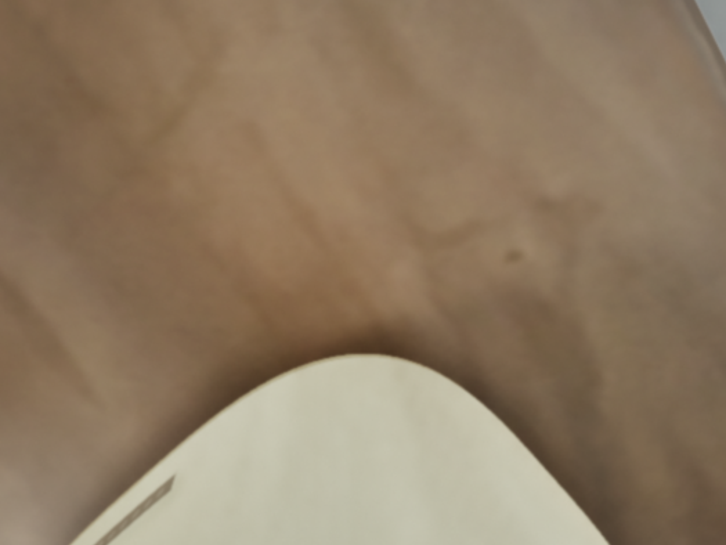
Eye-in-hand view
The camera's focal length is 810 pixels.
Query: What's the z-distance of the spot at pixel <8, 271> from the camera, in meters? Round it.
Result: Approx. 0.18 m.
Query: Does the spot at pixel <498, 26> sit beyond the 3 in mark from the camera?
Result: Yes.
